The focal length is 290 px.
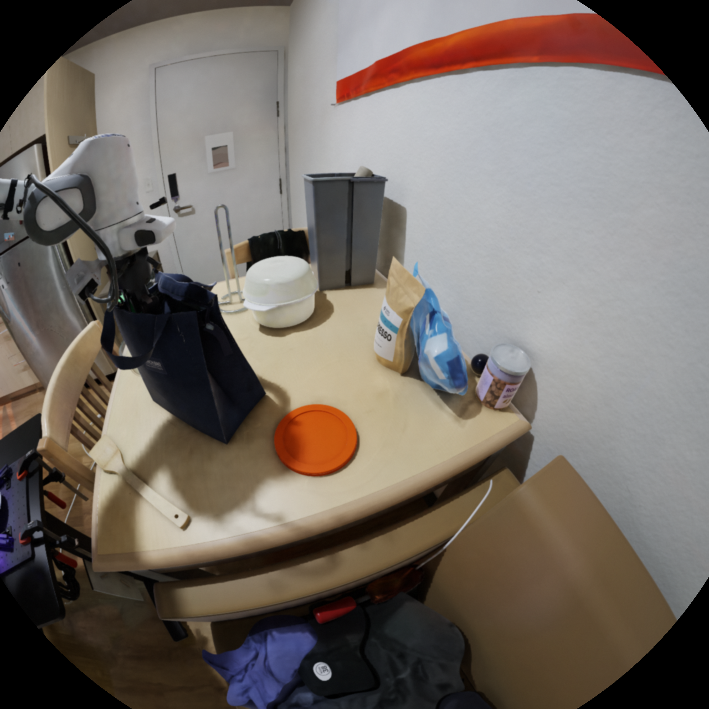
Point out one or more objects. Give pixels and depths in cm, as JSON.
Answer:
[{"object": "tall gray bin", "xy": [334, 195], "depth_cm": 70.1}, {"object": "white round container", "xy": [286, 272], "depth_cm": 67.3}, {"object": "blue plastic bag", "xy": [431, 332], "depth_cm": 48.3}, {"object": "wooden chair", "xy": [66, 394], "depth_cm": 43.3}, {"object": "navy blue bag", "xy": [196, 345], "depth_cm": 36.7}]

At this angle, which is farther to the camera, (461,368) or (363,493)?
(461,368)

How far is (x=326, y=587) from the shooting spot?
1.164ft

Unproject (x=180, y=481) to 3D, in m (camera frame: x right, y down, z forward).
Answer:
(-0.300, 0.219, 0.401)

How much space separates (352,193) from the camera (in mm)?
718

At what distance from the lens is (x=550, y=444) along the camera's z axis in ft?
1.63

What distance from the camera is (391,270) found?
58.6 cm

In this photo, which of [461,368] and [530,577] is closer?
[530,577]

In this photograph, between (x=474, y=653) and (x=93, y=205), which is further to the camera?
(x=474, y=653)

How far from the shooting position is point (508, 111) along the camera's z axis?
356 mm

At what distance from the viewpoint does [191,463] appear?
1.411ft

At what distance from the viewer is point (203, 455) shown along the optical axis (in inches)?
17.59

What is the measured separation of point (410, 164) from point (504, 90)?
0.38 meters

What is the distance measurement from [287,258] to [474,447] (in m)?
0.65

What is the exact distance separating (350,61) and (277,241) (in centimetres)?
83.8

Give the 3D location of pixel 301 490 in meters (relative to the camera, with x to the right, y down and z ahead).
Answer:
(-0.083, 0.214, 0.415)

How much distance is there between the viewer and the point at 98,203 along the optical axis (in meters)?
0.23

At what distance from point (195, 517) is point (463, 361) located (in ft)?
1.75
